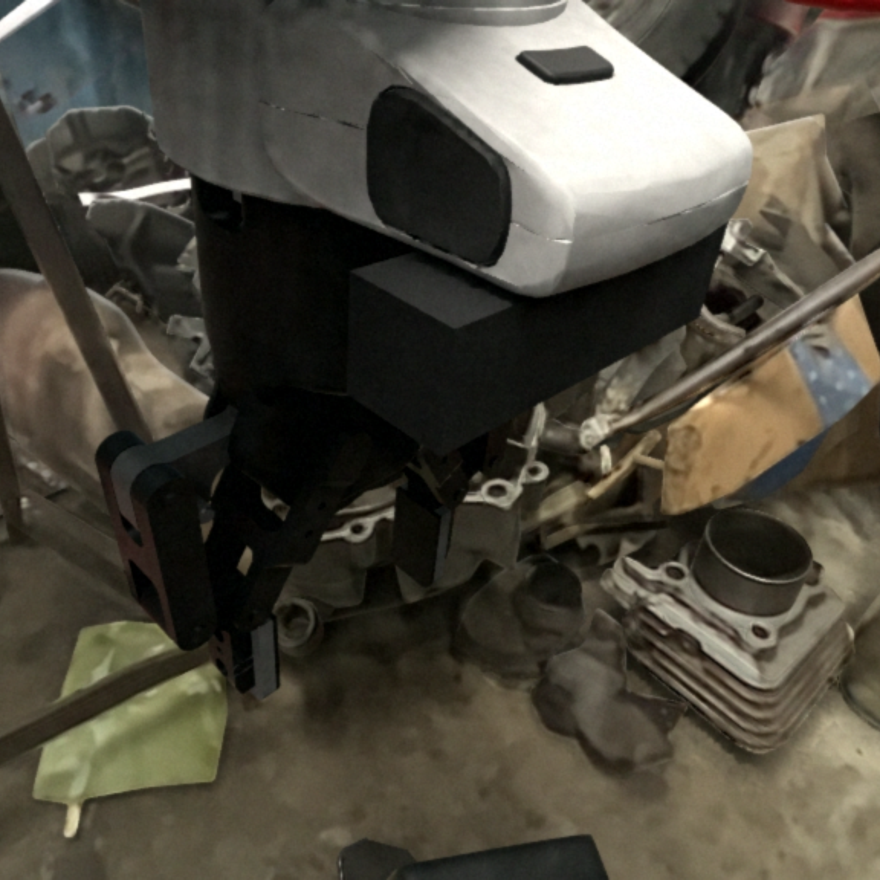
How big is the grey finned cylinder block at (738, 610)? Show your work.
Physical size: about 14.2 cm
Endpoints: (666, 687), (805, 540)
Size in pixels = sqrt((805 - 666)^2 + (687 - 540)^2) = 202 px
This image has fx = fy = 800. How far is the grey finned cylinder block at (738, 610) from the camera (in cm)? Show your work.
Depth = focal length * physical size / size in pixels = 800 * 14.2 / 202 = 56.2 cm
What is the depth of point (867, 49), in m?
0.714
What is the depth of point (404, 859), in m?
0.463
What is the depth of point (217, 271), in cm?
18.2
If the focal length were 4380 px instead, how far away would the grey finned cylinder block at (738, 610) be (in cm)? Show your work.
Depth = focal length * physical size / size in pixels = 4380 * 14.2 / 202 = 307.9 cm
